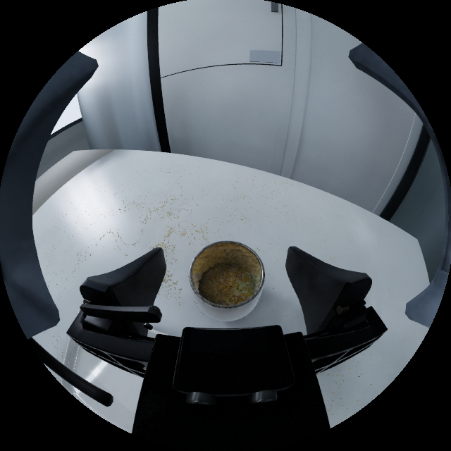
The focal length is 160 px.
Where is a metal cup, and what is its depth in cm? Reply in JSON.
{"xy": [241, 259], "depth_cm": 17.1}
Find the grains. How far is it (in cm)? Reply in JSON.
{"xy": [223, 285], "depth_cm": 16.0}
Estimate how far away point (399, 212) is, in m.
0.512
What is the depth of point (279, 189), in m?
0.347
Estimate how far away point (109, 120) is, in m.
1.057
